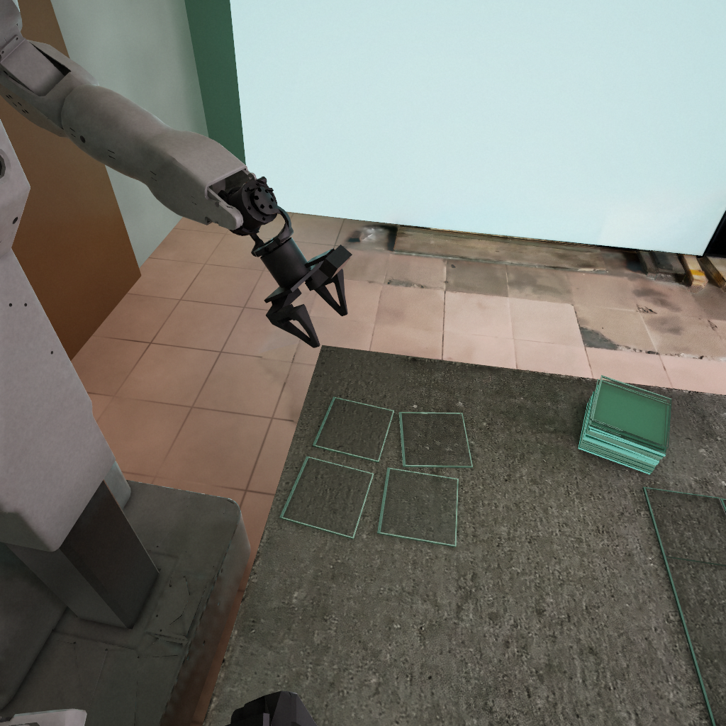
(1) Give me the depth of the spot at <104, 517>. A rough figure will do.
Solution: Roughly 83 centimetres.
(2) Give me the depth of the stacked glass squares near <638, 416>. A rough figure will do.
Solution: Roughly 71 centimetres.
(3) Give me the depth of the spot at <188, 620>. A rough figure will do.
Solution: Roughly 99 centimetres.
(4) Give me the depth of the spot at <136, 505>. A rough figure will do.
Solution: Roughly 117 centimetres.
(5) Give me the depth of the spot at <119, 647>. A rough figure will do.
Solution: Roughly 95 centimetres.
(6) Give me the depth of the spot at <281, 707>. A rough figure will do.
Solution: Roughly 36 centimetres.
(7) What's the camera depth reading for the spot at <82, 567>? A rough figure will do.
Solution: Roughly 80 centimetres.
